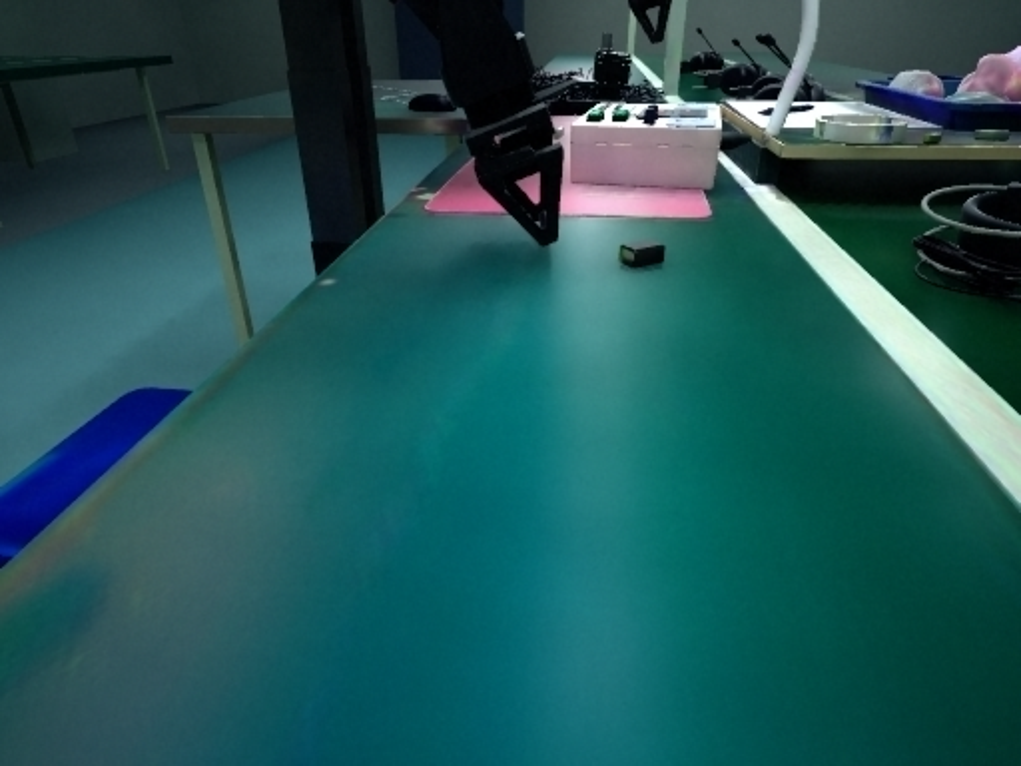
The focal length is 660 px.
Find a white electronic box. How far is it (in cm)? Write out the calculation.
Location: (679, 144)
Edge pixels: (570, 145), (743, 145)
Span in the image = 743 - 570 = 173 px
Physical span: about 20.7 cm
Distance from the camera = focal length * physical span / span in the image = 660 * 20.7 / 173 = 79.0 cm
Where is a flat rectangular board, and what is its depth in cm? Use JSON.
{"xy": [918, 150], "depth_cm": 71.0}
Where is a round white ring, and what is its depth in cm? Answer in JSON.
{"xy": [844, 134], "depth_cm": 71.4}
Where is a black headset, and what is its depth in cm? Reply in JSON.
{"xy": [994, 244], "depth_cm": 51.8}
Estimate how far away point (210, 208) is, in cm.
149.0
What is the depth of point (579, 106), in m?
1.397
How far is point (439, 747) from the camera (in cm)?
19.0
